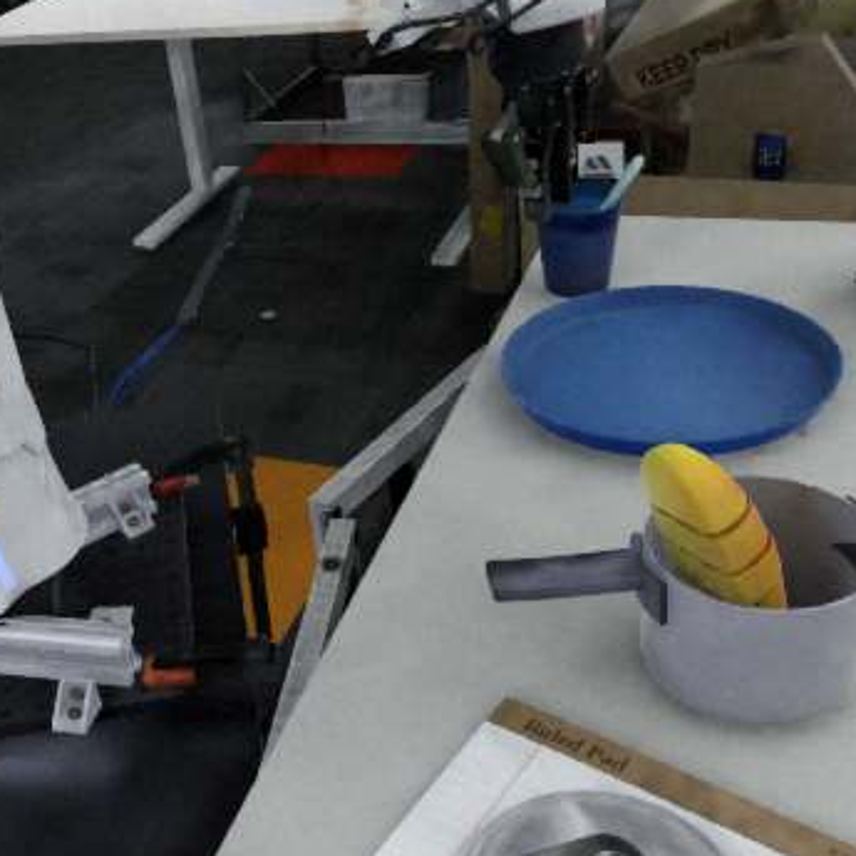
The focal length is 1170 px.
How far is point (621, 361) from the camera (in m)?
0.94
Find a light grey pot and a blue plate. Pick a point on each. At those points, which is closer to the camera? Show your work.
Light grey pot: at (762, 681), depth ≈ 59.2 cm
Blue plate: at (579, 393), depth ≈ 90.5 cm
Depths: 59.2 < 90.5
Answer: light grey pot
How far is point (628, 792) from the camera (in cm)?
58.5
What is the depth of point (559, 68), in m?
0.88
